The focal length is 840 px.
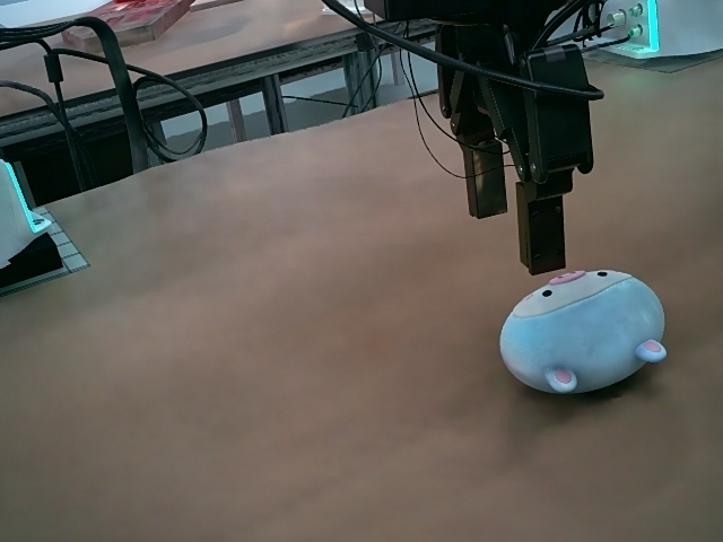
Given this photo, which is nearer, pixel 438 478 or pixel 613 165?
pixel 438 478

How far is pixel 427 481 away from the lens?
490 millimetres

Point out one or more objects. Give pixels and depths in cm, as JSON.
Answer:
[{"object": "light blue plush toy", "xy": [601, 348], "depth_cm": 51.2}]

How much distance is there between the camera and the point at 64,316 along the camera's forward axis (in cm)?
75.1

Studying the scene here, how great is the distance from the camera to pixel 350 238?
815mm

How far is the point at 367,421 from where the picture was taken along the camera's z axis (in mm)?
549

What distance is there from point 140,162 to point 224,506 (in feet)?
2.343

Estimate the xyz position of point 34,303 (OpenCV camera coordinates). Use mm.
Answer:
(-307, 30, 785)

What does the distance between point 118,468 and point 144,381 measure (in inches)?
4.00

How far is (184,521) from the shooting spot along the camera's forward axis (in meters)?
0.489

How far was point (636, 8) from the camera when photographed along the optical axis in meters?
1.230

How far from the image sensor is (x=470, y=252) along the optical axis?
75.2cm

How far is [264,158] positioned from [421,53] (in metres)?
0.740

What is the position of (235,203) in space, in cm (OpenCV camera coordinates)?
(-14.2, -7.6, 94.6)

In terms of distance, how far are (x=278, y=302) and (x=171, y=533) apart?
270 millimetres

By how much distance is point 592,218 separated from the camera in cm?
77.9

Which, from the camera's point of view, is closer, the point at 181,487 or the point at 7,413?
the point at 181,487

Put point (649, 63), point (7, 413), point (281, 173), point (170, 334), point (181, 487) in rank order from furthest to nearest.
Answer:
1. point (649, 63)
2. point (281, 173)
3. point (170, 334)
4. point (7, 413)
5. point (181, 487)
